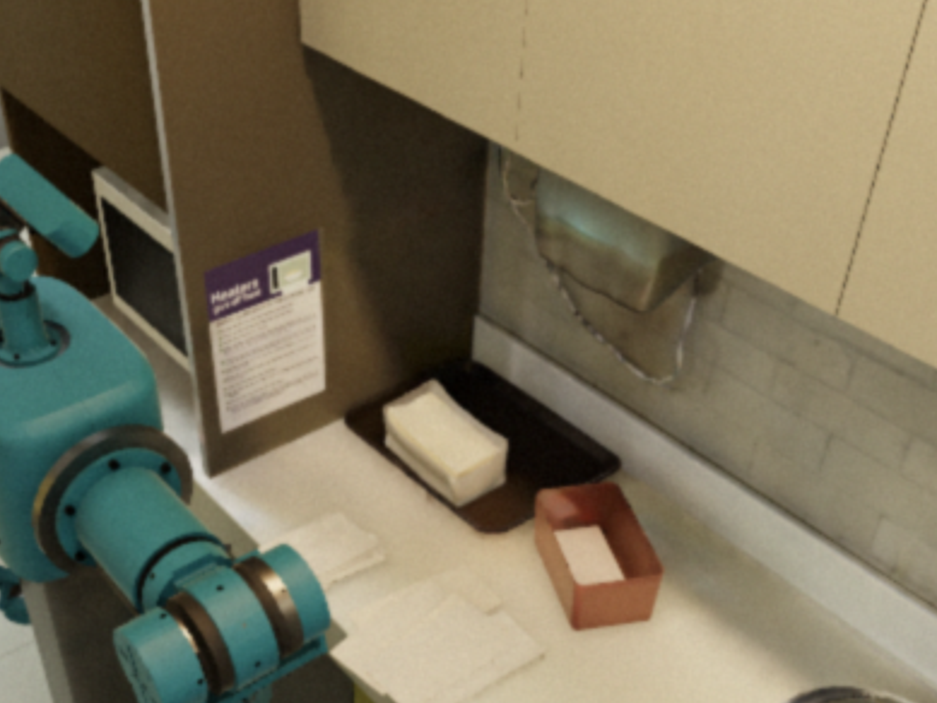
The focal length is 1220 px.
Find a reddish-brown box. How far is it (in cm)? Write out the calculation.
Pixel: (622, 600)
Edge pixels: (569, 486), (627, 623)
Size in the image = √((627 - 569)² + (623 - 486)²) = 149 px
True size ≈ 22.9 cm
Distance from the camera = focal length × true size / size in the image = 1220 × 22.9 / 149 = 187.5 cm
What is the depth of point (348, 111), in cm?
180.6
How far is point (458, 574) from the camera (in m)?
1.850
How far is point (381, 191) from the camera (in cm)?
192.8
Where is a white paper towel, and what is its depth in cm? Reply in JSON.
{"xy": [331, 554], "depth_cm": 187.8}
